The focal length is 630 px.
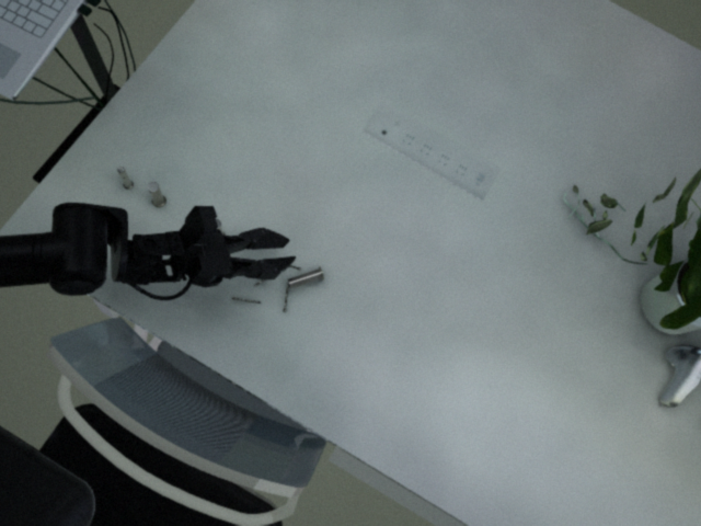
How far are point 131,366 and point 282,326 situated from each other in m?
0.26

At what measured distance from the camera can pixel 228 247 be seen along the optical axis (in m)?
1.05

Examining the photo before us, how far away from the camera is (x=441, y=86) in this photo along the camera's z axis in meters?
1.35

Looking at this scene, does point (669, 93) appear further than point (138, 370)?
Yes

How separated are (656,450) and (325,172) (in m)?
0.82

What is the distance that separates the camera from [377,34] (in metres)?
1.38

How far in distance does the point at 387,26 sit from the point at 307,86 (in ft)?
0.79

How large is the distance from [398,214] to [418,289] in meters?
0.16

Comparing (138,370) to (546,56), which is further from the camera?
(546,56)

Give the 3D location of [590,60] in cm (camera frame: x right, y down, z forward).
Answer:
(55.0, -46.2, 142.6)

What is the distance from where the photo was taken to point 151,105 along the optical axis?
1.26m

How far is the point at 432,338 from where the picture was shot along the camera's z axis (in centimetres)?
117.6

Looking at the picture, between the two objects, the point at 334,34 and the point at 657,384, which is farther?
the point at 334,34

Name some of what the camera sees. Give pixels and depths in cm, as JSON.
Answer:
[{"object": "potted plant", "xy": [699, 306], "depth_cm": 107.6}, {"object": "chair", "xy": [164, 414], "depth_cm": 99.4}]

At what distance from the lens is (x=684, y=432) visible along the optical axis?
117.6 centimetres

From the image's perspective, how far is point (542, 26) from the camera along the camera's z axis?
144.0 cm

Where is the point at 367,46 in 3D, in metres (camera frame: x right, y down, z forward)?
(0.037, -0.470, 1.364)

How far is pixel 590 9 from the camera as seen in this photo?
1474mm
